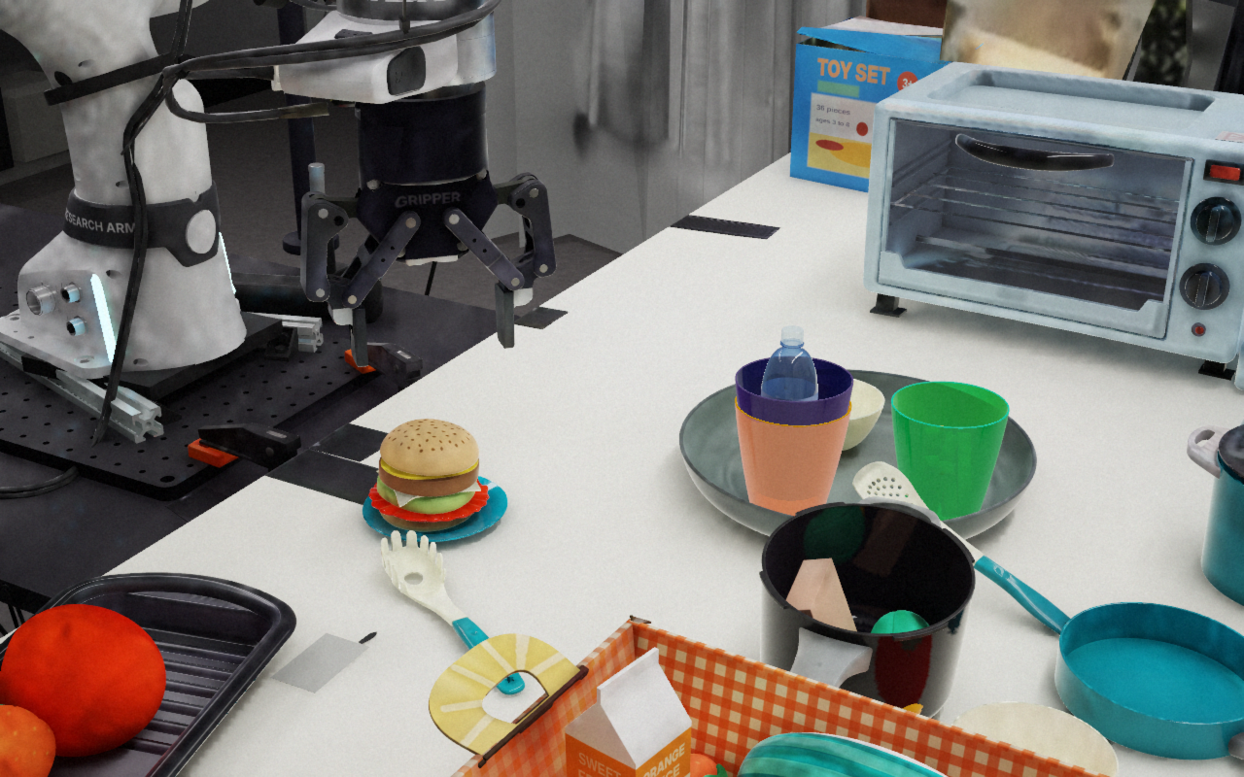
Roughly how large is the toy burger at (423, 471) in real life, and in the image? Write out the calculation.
Physical size ~ 7.6 cm
Opposite edges: (411, 420), (437, 530)
Apparent size = sqrt((437 - 411)**2 + (530 - 420)**2) = 113 px
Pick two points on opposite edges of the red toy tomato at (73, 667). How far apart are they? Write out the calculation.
Physical size ~ 8.2 cm
Opposite edges: (24, 622), (140, 730)
Apparent size = sqrt((140 - 24)**2 + (730 - 622)**2) = 158 px
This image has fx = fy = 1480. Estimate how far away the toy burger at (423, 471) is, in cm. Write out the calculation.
Depth = focal length * physical size / apparent size = 1480 * 7.6 / 113 = 99.5 cm
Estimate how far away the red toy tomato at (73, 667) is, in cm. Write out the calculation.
Depth = focal length * physical size / apparent size = 1480 * 8.2 / 158 = 76.8 cm
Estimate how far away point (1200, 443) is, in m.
1.123
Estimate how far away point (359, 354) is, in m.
0.878
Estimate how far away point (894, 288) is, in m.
1.326
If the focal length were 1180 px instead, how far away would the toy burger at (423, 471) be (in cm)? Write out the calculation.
Depth = focal length * physical size / apparent size = 1180 * 7.6 / 113 = 79.4 cm
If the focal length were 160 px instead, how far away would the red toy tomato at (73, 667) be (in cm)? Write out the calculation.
Depth = focal length * physical size / apparent size = 160 * 8.2 / 158 = 8.3 cm
